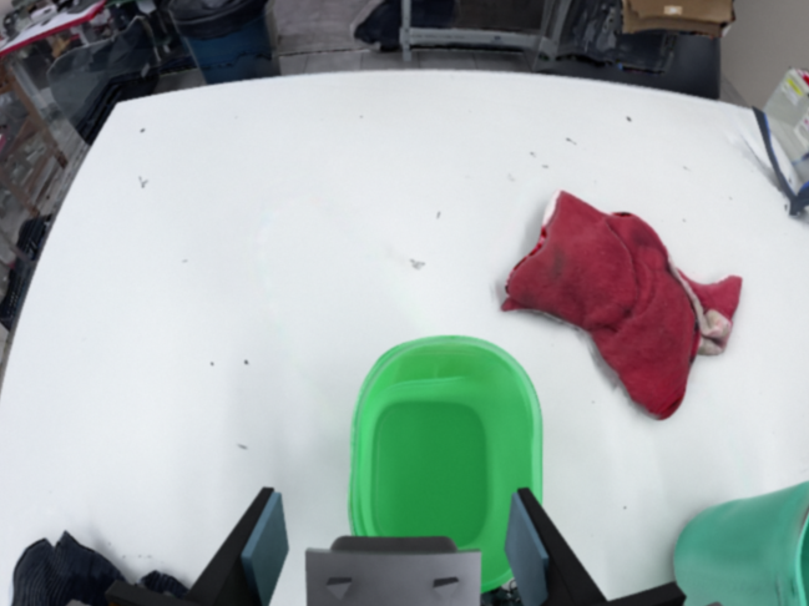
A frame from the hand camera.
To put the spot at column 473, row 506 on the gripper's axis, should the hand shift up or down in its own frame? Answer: Down.
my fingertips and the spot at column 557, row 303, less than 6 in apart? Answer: No.
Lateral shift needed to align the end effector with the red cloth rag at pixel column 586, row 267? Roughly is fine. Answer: Right: 9 in.
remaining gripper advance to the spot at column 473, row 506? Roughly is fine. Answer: 9 in.
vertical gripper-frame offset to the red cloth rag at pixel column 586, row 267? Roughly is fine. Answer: Up: 3 in.
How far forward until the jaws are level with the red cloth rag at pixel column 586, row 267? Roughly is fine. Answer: 13 in.
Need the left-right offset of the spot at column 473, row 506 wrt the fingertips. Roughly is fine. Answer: Right: 3 in.
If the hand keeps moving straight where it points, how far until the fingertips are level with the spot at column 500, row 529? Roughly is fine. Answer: 6 in.
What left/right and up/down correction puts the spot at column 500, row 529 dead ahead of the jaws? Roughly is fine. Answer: Right: 3 in / down: 5 in.
